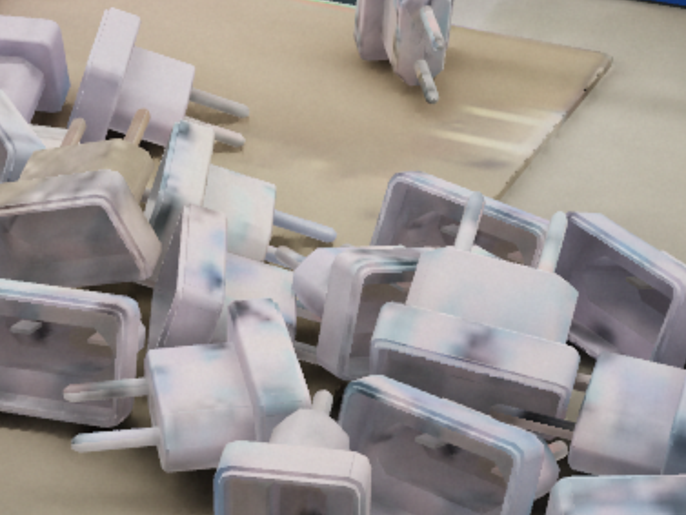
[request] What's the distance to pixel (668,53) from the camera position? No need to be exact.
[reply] 64 cm
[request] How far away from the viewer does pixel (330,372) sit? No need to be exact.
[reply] 47 cm
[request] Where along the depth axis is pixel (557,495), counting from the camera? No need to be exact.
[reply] 39 cm
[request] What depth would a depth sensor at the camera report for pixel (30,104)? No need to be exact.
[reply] 56 cm
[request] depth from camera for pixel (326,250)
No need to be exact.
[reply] 47 cm
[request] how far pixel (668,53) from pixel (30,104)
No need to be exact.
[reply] 21 cm
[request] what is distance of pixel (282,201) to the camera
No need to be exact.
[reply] 54 cm
